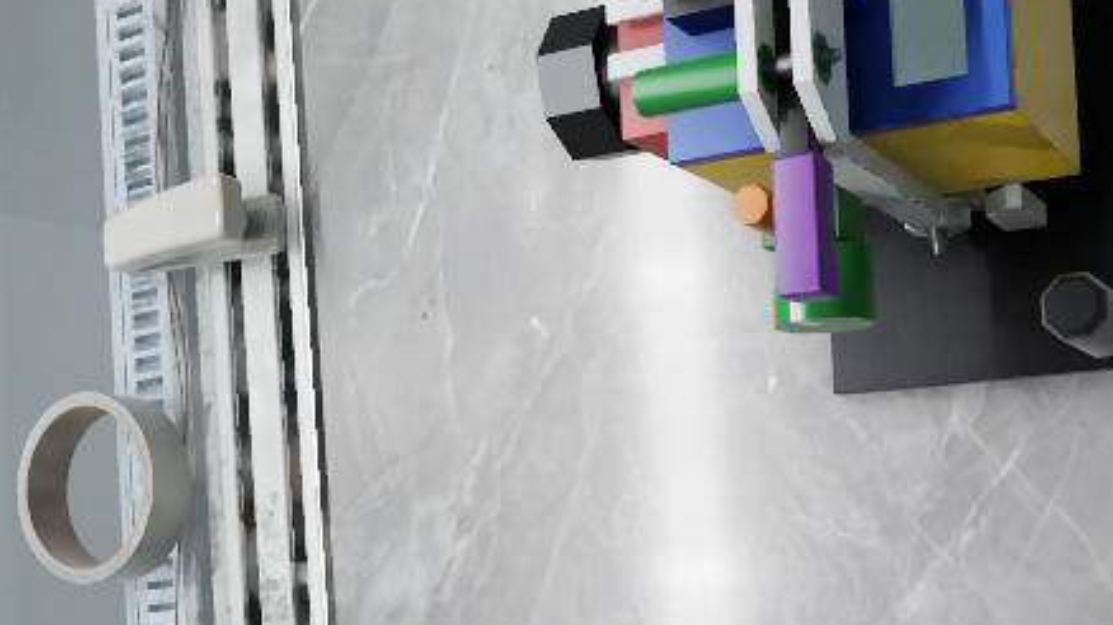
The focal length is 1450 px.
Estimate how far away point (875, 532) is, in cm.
55.7
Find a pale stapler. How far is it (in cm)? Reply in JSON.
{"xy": [161, 237], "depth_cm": 66.6}
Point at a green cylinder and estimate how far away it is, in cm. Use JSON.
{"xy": [664, 85], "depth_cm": 41.1}
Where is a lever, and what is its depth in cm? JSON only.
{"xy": [814, 229], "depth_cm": 39.7}
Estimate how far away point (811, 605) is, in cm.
56.7
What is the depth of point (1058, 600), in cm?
52.5
